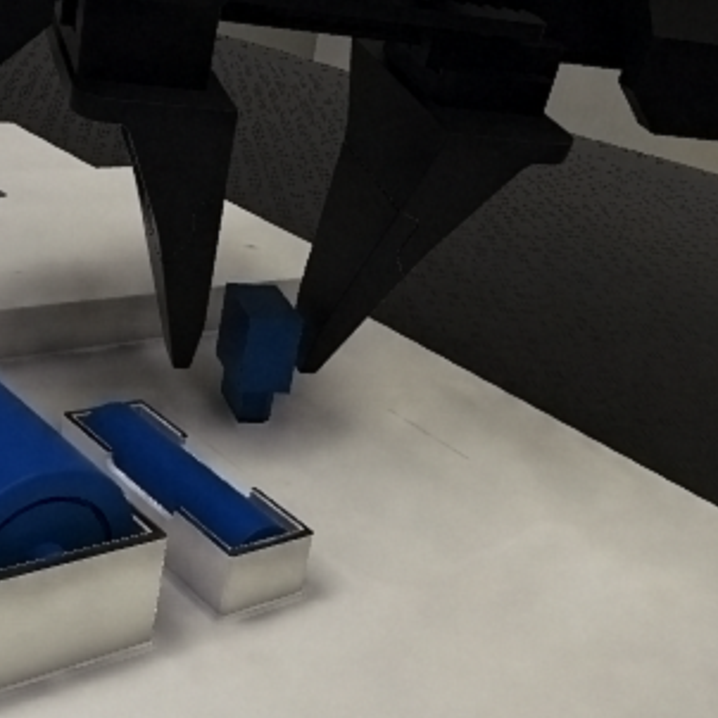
Query: Camera distance of the thin blue rod at column 155, row 471?
Result: 20.6 cm
Query: What is the Euclidean distance between the thin blue rod at column 155, row 471 and the spot at column 486, row 3?
Result: 11.4 cm
Query: Tell me how much more distant the spot at column 474, row 426 is than the spot at column 210, row 34.
Result: 7.6 cm
Query: Quick one: depth of the spot at column 374, row 243?
Result: 24.5 cm
Query: ok so the spot at column 602, row 417 and the spot at column 488, row 664, which one is further away from the camera in this shot
Result: The spot at column 602, row 417
Query: The spot at column 234, row 614 or the spot at column 486, row 3: which one is nearer the camera?
Result: The spot at column 234, row 614
Query: What's the 3D distance the spot at column 374, row 243 to the spot at column 488, row 664?
Result: 9.1 cm
